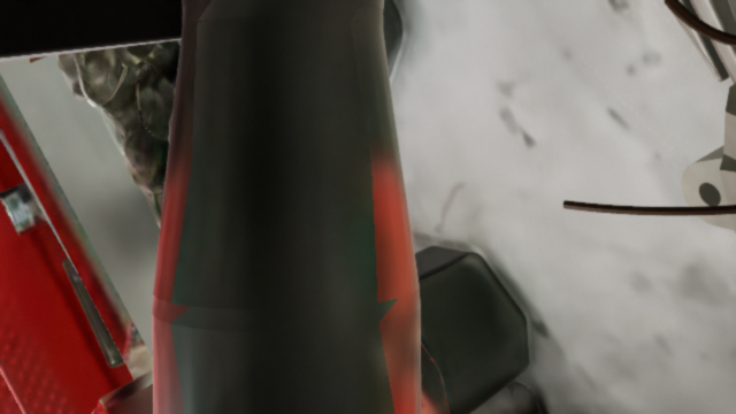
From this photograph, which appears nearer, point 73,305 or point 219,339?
point 219,339

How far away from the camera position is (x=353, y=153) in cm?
8.5

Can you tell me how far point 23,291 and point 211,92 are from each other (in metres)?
0.59

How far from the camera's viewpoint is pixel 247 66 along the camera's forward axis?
83mm

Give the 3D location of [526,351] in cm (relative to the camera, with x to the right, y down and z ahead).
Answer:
(6.8, 6.2, 37.5)

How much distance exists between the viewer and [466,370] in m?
0.36

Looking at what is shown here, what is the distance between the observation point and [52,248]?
64.0 cm

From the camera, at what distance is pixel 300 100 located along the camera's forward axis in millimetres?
83

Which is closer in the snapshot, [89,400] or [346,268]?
[346,268]

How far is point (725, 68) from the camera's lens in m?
0.21

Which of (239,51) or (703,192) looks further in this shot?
(703,192)

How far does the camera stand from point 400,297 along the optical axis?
8.8 centimetres

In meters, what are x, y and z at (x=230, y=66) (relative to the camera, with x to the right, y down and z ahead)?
(-0.013, -0.014, 0.084)

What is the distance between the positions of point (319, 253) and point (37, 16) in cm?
5.9

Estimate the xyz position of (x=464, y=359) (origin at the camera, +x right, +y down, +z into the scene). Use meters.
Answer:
(0.039, 0.062, 0.354)

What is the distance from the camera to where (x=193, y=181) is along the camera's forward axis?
8.5 cm

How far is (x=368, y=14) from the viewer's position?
88 mm

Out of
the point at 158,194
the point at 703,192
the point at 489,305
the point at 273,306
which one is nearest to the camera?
the point at 273,306

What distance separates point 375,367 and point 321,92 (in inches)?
1.07

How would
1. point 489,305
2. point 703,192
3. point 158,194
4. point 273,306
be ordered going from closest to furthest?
point 273,306
point 703,192
point 489,305
point 158,194

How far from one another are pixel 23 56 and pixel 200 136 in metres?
0.05

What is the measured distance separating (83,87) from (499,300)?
345 millimetres
